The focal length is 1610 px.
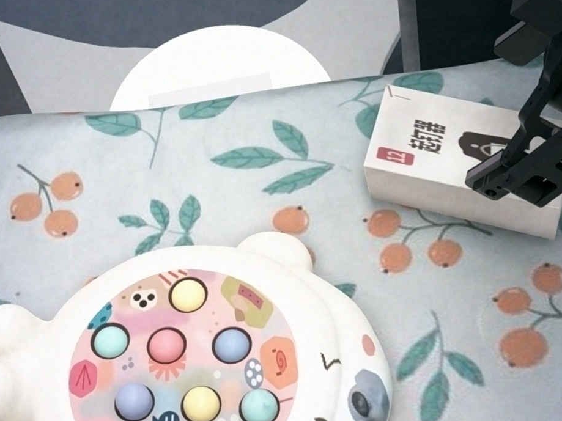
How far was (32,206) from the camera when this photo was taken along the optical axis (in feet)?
3.574

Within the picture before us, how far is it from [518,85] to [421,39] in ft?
0.639

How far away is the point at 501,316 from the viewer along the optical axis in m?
1.015

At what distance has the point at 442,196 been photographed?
3.346 ft

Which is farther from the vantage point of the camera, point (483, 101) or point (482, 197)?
point (483, 101)

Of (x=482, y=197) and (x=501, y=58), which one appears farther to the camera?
(x=501, y=58)

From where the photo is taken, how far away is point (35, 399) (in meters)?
0.979

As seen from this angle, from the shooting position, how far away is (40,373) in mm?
983

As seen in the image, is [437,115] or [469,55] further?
[469,55]

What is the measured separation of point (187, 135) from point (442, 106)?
0.605 ft

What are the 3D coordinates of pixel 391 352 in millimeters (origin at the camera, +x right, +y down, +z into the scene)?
(69, 89, 1012)

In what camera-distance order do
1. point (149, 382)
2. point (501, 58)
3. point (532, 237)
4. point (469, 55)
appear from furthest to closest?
point (469, 55) → point (501, 58) → point (532, 237) → point (149, 382)

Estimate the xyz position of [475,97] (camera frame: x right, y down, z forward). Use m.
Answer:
(0.132, -0.077, 1.086)

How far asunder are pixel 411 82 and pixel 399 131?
0.090 metres

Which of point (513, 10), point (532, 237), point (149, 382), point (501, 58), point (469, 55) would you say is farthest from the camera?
point (469, 55)

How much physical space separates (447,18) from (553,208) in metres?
0.307

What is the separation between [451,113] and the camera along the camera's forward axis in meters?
1.019

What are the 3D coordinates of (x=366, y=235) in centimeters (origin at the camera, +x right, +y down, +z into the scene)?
(5.6, 1.6, 105.1)

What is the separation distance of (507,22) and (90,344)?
467 millimetres

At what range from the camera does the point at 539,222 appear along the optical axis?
1012 millimetres

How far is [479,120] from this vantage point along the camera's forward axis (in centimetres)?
101.4

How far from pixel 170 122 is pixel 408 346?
0.233 m

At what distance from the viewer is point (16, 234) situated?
1081mm
